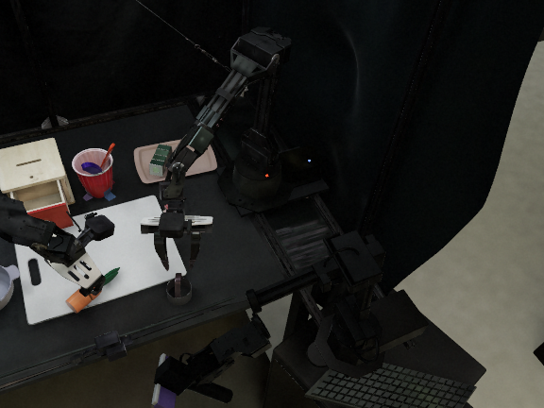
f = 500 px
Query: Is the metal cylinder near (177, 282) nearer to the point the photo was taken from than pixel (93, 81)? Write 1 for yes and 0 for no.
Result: 1
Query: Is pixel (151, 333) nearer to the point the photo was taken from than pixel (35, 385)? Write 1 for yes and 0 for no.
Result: 1
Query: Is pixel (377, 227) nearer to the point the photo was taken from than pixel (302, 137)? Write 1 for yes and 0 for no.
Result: 1
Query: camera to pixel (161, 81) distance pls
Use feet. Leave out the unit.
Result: 5.1
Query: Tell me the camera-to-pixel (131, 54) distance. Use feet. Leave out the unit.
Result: 4.8
